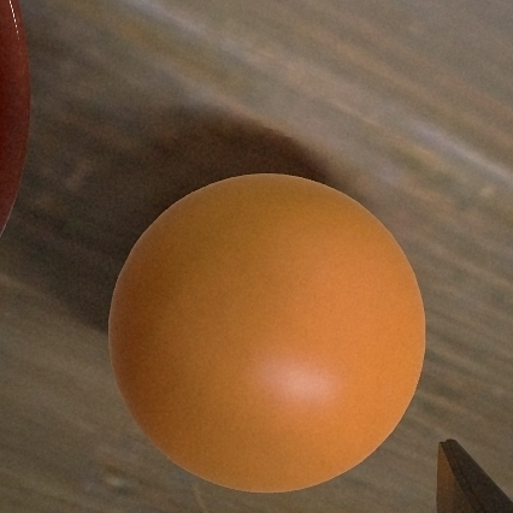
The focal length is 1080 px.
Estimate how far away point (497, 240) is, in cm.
29.5
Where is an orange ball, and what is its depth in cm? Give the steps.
Pixel: (294, 375)
Opposite edges: (266, 173), (266, 492)
Size in the image = 492 - 173 = 319 px
Physical size ≈ 7.2 cm
Distance from the camera = focal length × physical size / size in the image = 1080 × 7.2 / 319 = 24.4 cm
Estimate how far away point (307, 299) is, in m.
0.227
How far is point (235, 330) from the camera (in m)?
0.225
